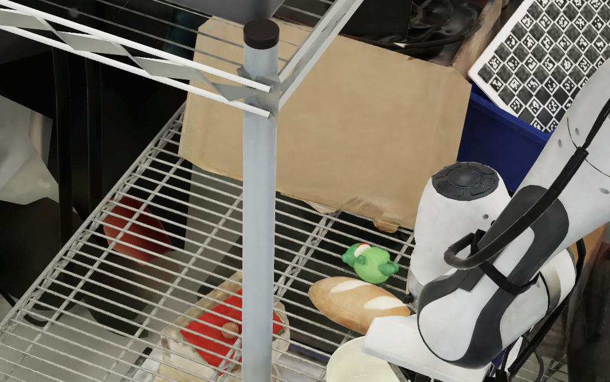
1. Range to the green plush toy @ (x=374, y=263)? Measure in feet. No need to be exact.
It's roughly 8 ft from the lens.
2. Depth estimate for the point at (x=289, y=109), please. Measure in feet. No need to be exact.
I'd estimate 8 ft.
3. Okay, the point at (x=302, y=151) versus the point at (x=563, y=208): which one's closer to the camera?
The point at (x=563, y=208) is in front.
4. If I drew a straight line from the green plush toy @ (x=374, y=263) to the point at (x=563, y=208), how long would it be? Measure in feet. No need to be exact.
Roughly 2 ft.
5. Distance, the point at (x=289, y=109) to the point at (x=100, y=208)? Measure in feet. No need to be exact.
1 ft
6. How far does the point at (x=306, y=18) lie from the point of view of this shot? Measure in feet. No need to be exact.
The depth is 8 ft.
7. At what distance from the camera does the point at (x=100, y=208) appear? Measure in feet. No need to be exact.
It's roughly 8 ft from the lens.
